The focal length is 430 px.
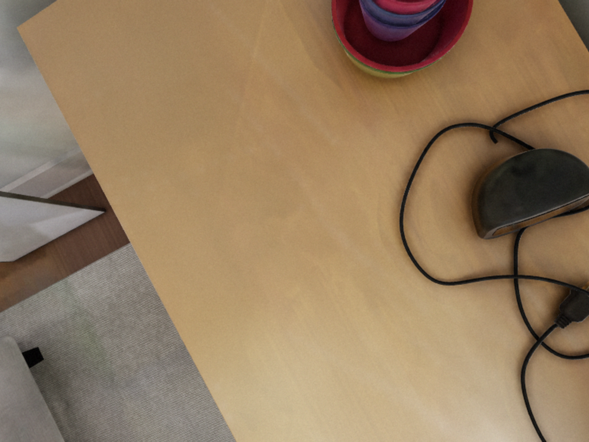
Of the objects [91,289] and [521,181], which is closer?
[521,181]

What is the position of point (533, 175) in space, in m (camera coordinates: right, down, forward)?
(0.204, -0.039, 0.384)

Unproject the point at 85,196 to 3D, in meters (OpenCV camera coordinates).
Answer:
(-0.625, -0.072, 1.250)

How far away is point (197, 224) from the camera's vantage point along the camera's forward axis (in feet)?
1.462

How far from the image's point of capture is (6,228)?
100.8 centimetres

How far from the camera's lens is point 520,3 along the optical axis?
423 millimetres

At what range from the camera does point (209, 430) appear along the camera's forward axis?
1219mm

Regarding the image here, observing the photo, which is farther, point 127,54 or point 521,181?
point 127,54

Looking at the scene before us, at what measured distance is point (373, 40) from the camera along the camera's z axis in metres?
0.421

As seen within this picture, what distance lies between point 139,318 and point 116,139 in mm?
905

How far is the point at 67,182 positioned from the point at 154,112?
3.097 ft

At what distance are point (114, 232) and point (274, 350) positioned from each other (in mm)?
956

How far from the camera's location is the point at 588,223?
0.423 m

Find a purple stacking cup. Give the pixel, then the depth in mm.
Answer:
(370, 22), 379 mm

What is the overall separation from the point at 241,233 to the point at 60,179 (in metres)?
0.965

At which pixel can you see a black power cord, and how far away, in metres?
(584, 306), 0.409 metres

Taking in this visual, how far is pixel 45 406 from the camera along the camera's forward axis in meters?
1.107

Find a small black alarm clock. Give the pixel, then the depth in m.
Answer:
(495, 204), 0.387 m

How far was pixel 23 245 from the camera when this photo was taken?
1.174 metres

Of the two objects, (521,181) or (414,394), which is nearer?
(521,181)
